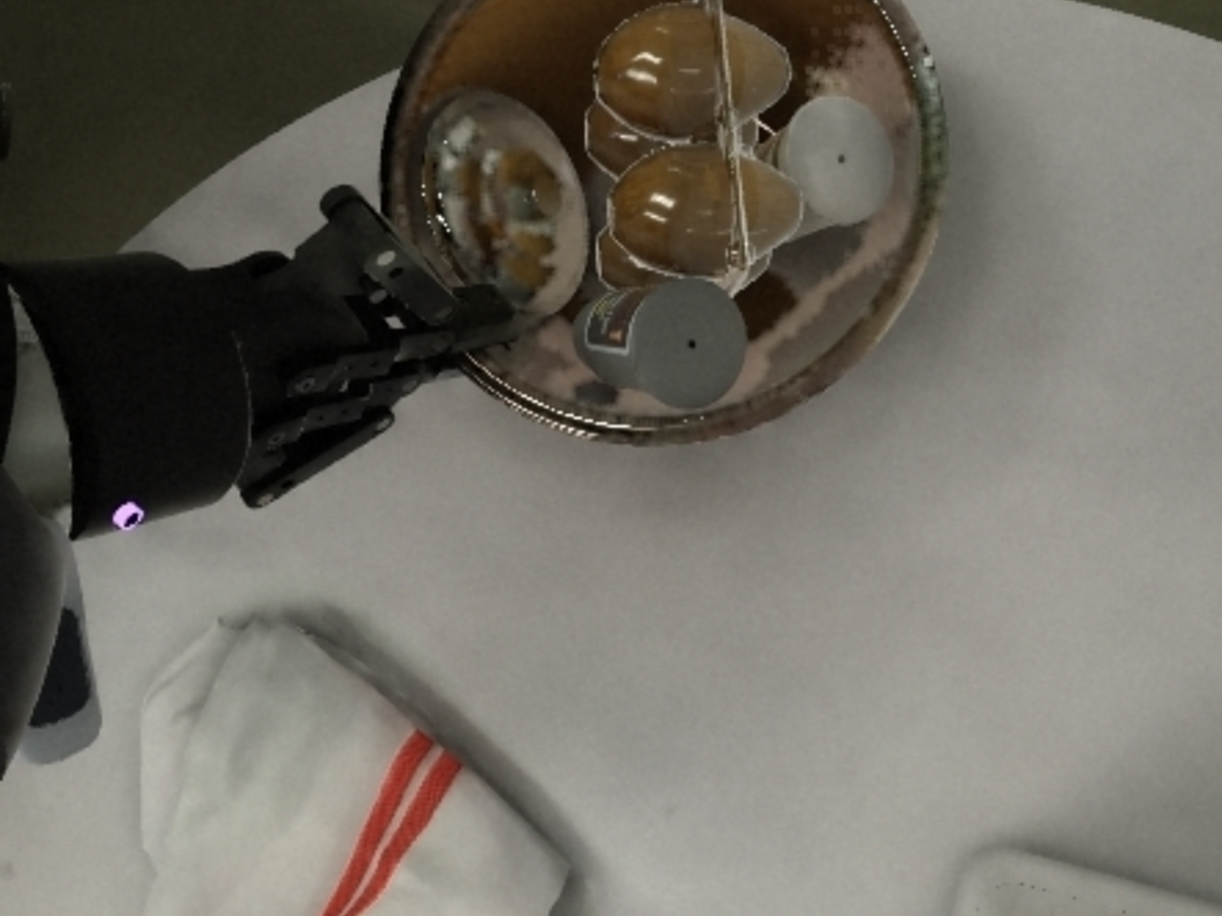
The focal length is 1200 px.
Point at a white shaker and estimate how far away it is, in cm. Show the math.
Location: (859, 153)
Edge pixels: (806, 102), (848, 223)
Span in the image = √((848 − 806)² + (223 − 102)²) = 128 px
True span ≈ 4.3 cm
Distance = focal length × true span ÷ span in the image = 1200 × 4.3 ÷ 128 = 40.3 cm
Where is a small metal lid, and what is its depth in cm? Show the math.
Location: (506, 155)
Edge pixels: (468, 94), (542, 317)
Span in the image = √((542 − 468)² + (317 − 94)²) = 235 px
True span ≈ 8.6 cm
Distance = focal length × true span ÷ span in the image = 1200 × 8.6 ÷ 235 = 43.9 cm
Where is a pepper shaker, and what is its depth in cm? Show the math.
Location: (666, 329)
Edge pixels: (651, 287), (671, 408)
Span in the image = √((671 − 651)² + (408 − 287)²) = 123 px
True span ≈ 4.1 cm
Distance = focal length × true span ÷ span in the image = 1200 × 4.1 ÷ 123 = 40.0 cm
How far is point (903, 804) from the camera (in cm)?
48.6
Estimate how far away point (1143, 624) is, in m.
0.48
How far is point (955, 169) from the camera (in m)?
0.50
